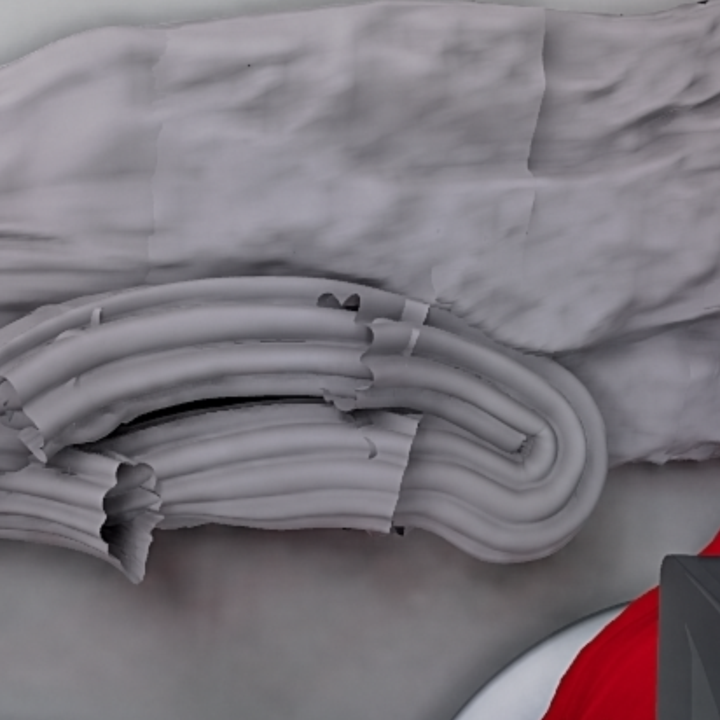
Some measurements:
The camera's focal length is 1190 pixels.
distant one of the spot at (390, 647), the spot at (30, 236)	The spot at (390, 647).
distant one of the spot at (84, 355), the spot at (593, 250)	The spot at (593, 250).
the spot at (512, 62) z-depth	28cm.
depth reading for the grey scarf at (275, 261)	28cm.
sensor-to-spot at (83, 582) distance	31cm.
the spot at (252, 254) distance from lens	27cm.
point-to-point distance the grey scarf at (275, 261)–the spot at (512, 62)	7cm.
